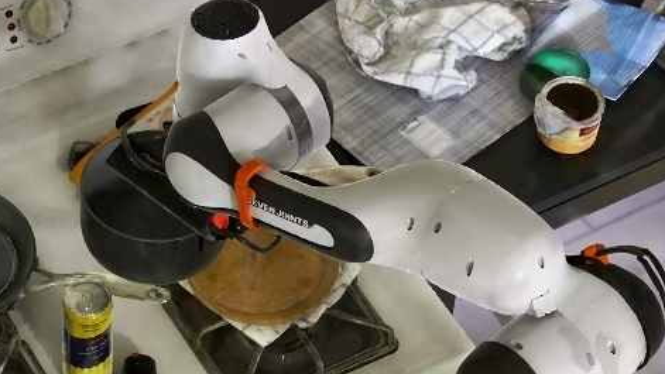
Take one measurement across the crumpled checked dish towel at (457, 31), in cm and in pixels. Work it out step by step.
True span ≈ 25.6 cm
Edge pixels: (340, 31), (530, 31)
Span in pixels = 530 - 340 = 190 px
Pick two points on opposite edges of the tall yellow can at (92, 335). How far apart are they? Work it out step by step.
True span ≈ 5.6 cm
Edge pixels: (62, 335), (112, 335)
Span in pixels = 112 - 62 = 50 px
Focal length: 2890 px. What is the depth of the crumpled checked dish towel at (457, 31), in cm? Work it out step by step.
Depth = focal length · true span / span in pixels = 2890 · 25.6 / 190 = 389.4 cm
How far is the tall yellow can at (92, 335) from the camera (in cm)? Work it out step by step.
Depth = focal length · true span / span in pixels = 2890 · 5.6 / 50 = 323.7 cm
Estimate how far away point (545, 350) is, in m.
2.624
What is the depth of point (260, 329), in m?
3.331
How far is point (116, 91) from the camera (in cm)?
358.1
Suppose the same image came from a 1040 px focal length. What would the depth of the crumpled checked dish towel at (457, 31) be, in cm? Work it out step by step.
Depth = focal length · true span / span in pixels = 1040 · 25.6 / 190 = 140.1 cm
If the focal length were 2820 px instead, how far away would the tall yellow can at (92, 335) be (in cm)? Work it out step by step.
Depth = focal length · true span / span in pixels = 2820 · 5.6 / 50 = 315.8 cm
